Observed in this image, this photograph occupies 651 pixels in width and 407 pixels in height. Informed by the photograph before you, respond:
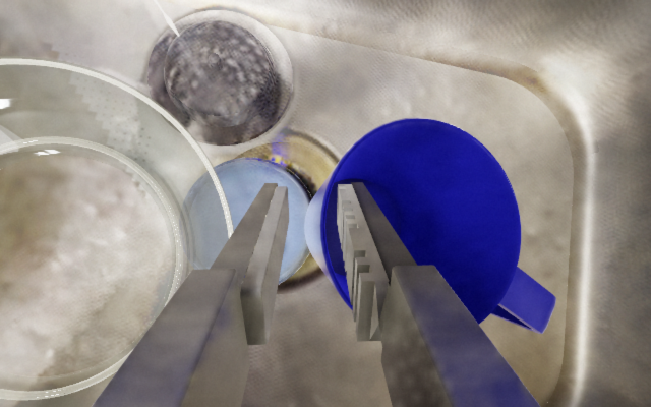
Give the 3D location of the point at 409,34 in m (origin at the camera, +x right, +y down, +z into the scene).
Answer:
(0.058, -0.117, 0.193)

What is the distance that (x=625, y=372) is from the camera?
0.170 m

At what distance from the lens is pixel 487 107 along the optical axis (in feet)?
0.662

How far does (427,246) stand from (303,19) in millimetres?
168

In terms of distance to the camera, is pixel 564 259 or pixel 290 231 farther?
pixel 564 259

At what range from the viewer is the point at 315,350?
17.3 centimetres

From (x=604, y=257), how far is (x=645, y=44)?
133 millimetres

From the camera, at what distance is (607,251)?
188 mm

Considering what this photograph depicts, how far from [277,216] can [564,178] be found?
0.235m

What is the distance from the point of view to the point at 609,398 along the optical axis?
174mm

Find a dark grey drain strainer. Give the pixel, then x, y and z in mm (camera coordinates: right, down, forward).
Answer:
(227, 54), at (-59, -90, 167)

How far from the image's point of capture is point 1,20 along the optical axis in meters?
0.169

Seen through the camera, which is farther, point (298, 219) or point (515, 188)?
point (515, 188)

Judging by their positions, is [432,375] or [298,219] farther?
[298,219]

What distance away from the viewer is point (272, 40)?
0.183 meters

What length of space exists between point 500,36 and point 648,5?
0.068m

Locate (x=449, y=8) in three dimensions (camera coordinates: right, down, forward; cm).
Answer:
(7.8, -12.3, 17.5)

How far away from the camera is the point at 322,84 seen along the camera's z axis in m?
0.189
